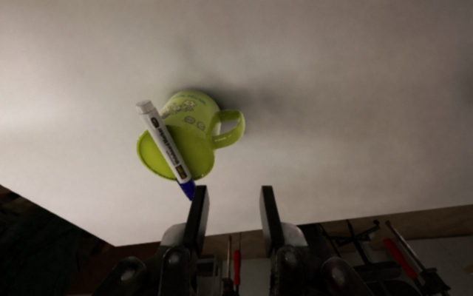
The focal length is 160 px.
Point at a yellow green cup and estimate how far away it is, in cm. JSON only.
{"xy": [194, 112], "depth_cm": 18.2}
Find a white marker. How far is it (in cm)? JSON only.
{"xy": [179, 170], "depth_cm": 17.1}
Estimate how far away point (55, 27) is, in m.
0.182
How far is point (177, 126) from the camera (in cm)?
15.2
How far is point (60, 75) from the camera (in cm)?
21.4
